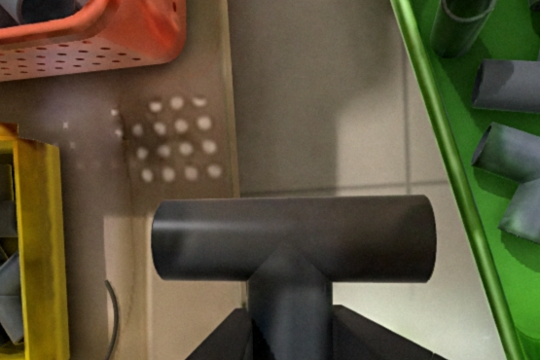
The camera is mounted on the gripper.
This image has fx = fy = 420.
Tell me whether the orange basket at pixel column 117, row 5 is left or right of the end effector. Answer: Left, judging by the image.
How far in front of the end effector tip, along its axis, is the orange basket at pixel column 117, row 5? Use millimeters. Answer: Roughly 63 millimeters ahead of the tips.
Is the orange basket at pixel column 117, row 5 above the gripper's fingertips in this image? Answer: Yes.
